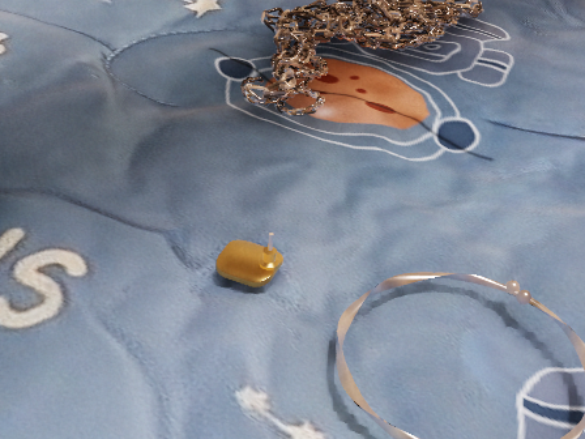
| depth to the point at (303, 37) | 281 millimetres. |
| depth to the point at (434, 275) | 199 millimetres. |
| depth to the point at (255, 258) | 198 millimetres. |
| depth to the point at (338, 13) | 293 millimetres. |
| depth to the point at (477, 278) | 199 millimetres. |
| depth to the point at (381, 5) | 307 millimetres. |
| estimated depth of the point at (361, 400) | 168 millimetres. |
